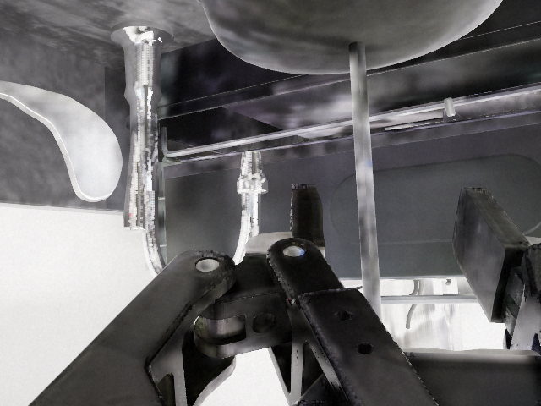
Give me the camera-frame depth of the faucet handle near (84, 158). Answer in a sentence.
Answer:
The range from the camera to the faucet handle near (84, 158) is 10.6 in.
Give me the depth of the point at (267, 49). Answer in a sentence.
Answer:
The range from the camera to the point at (267, 49) is 7.0 in.
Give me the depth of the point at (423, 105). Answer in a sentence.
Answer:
The range from the camera to the point at (423, 105) is 11.7 in.
